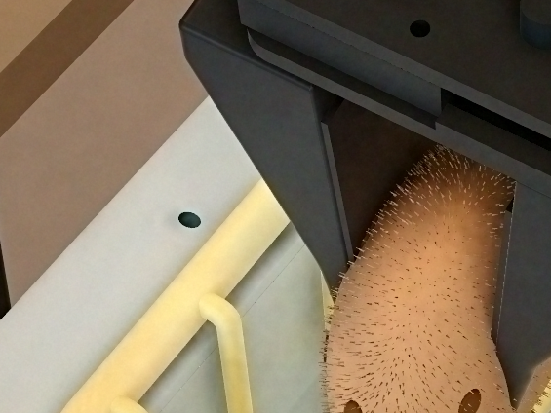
Question: Say which is more distant from the camera: the yellow dish rack near <163, 323> or the spot at pixel <492, 205>.
(A) the yellow dish rack near <163, 323>
(B) the spot at pixel <492, 205>
Answer: A

Question: Say which is more distant from the camera: the spot at pixel <486, 86> or the spot at pixel <256, 291>.
(A) the spot at pixel <486, 86>
(B) the spot at pixel <256, 291>
Answer: B

Question: Say which is more distant from the camera: the spot at pixel <287, 361> or the spot at pixel <536, 340>.
(A) the spot at pixel <536, 340>
(B) the spot at pixel <287, 361>
Answer: B

Question: Could you work out the distance between the spot at pixel <492, 205> and the yellow dish rack near <163, 323>?
(A) 0.20 m
(B) 0.10 m
Answer: B

Question: The spot at pixel <219, 287> — depth?
(A) 0.71 m
(B) 0.47 m
Answer: B

Question: Tell me the distance from the viewpoint to the spot at pixel <61, 276>.
(A) 1.69 m
(B) 0.90 m
(C) 0.48 m
Answer: C

Question: Roughly how far is the spot at pixel <61, 276> from the spot at pixel <256, 291> in the actual scene?
(A) 0.03 m
(B) 0.02 m
(C) 0.01 m
Answer: A

